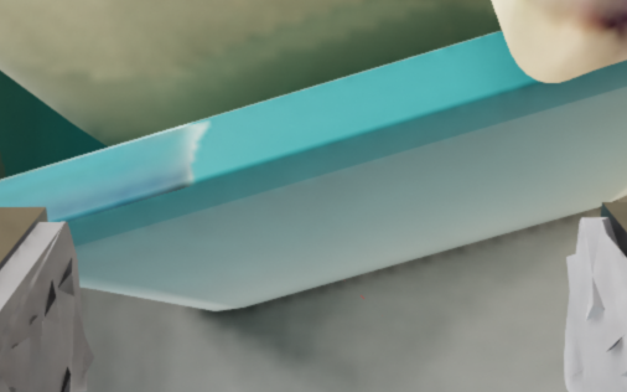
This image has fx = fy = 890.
Distance of the surface at (x=449, y=242) from camera < 40 inches? Reply YES or NO. YES.
Estimate the camera's range to the surface at (x=480, y=81). 10.7 inches.
How far from the camera would you say the surface at (x=511, y=212) is? 22.1 inches.
Is the surface at (x=395, y=135) farther from the camera than the surface at (x=206, y=256), or is it the other way around? The surface at (x=206, y=256).
the surface at (x=341, y=39) further than 26 inches from cam
Reply YES or NO. NO.
